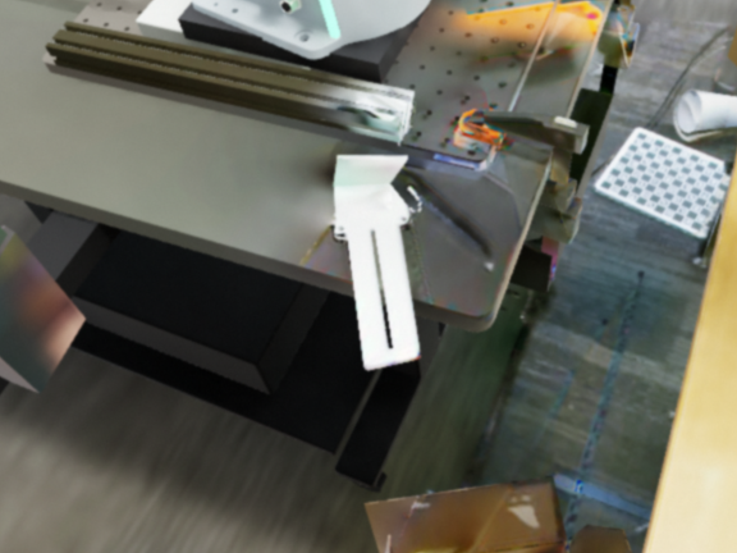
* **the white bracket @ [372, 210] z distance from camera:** 0.63 metres
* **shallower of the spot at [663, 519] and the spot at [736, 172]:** the spot at [663, 519]
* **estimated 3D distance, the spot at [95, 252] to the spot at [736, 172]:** 0.53 metres
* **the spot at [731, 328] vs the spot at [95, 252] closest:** the spot at [731, 328]
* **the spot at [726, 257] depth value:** 0.52 metres
